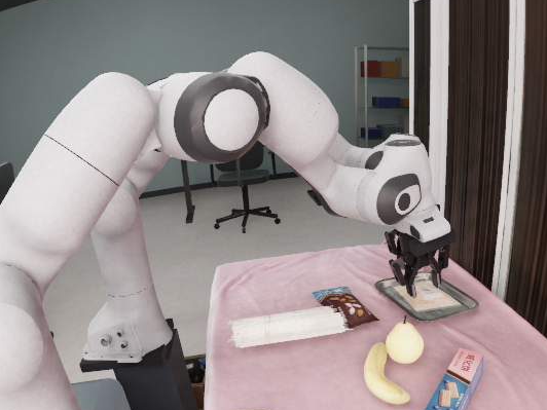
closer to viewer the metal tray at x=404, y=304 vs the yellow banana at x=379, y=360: yellow banana
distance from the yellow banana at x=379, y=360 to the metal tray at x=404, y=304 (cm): 30
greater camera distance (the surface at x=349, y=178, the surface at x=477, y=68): surface at x=477, y=68
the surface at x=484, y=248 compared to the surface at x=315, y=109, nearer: surface at x=315, y=109
